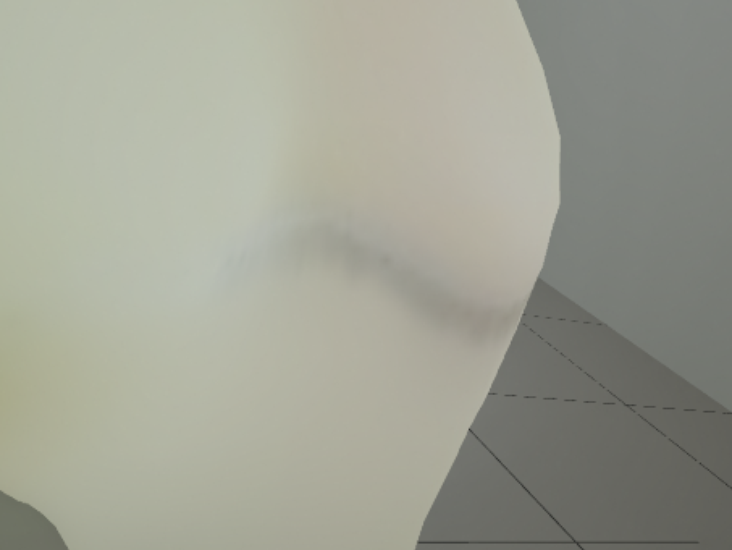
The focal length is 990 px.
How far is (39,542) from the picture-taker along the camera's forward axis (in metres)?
0.17

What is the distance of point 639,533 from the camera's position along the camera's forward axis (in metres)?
1.92

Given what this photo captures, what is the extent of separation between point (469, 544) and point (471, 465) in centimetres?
30.8

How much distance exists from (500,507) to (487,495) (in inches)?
1.52

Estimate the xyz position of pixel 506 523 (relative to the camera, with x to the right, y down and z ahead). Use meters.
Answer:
(0.258, 0.455, 1.803)

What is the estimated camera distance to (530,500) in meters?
1.92

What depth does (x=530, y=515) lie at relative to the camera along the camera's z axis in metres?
1.86

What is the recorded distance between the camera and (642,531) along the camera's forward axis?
1925mm

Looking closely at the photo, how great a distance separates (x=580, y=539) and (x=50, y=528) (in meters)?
1.77

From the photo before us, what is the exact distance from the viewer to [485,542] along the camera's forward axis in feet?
5.63

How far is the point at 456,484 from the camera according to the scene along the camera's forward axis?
189.3 centimetres

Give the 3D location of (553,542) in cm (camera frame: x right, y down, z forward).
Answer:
(33.9, 48.5, 178.3)

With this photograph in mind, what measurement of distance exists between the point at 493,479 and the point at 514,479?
0.05m

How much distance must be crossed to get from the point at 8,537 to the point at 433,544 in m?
1.57

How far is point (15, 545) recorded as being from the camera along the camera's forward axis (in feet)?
0.53

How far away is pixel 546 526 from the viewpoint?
6.020 ft

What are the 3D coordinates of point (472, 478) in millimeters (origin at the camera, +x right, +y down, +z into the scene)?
(210, 400, 1939)

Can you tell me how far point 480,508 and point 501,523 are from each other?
0.164 ft
